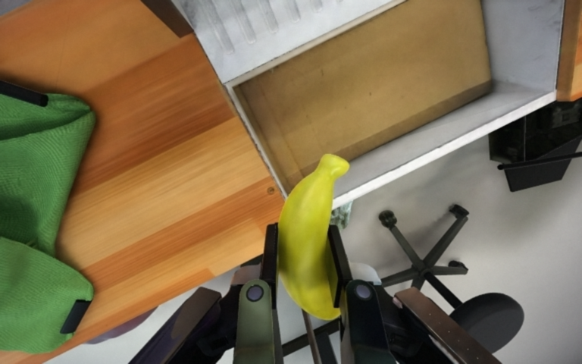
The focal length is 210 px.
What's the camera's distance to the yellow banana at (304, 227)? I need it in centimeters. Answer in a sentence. The yellow banana at (304, 227) appears at a camera distance of 10.3 cm.
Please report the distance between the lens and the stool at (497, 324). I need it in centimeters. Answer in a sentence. From the lens, the stool at (497, 324) is about 69.7 cm away.
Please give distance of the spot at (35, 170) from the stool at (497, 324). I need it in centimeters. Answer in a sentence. From the spot at (35, 170) to the stool at (497, 324) it is 113.4 cm.
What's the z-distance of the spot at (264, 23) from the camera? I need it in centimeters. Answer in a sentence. Looking through the camera, the spot at (264, 23) is about 15.4 cm away.
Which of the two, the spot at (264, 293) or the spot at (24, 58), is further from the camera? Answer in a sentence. Of the spot at (264, 293) and the spot at (24, 58), the one sitting further away is the spot at (24, 58).
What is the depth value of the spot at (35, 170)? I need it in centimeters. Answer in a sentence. Relative to the camera, the spot at (35, 170) sits at a depth of 15.4 cm.
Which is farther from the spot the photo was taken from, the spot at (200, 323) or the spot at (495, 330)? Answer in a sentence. As for the spot at (200, 323) and the spot at (495, 330), the farther away is the spot at (495, 330).
